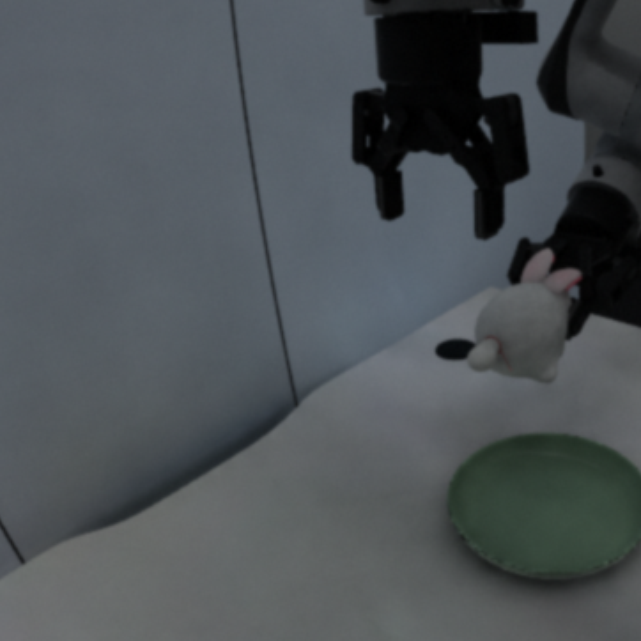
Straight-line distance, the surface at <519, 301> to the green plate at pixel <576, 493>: 21.0 cm.
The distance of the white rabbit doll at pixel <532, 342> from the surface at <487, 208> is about 15.9 cm.
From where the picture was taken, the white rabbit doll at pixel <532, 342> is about 53.2 cm away.
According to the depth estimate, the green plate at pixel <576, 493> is 58.4 cm from the camera.
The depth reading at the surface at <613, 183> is 60.9 cm.
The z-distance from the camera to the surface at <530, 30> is 42.2 cm.
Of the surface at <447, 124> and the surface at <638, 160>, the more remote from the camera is the surface at <638, 160>.
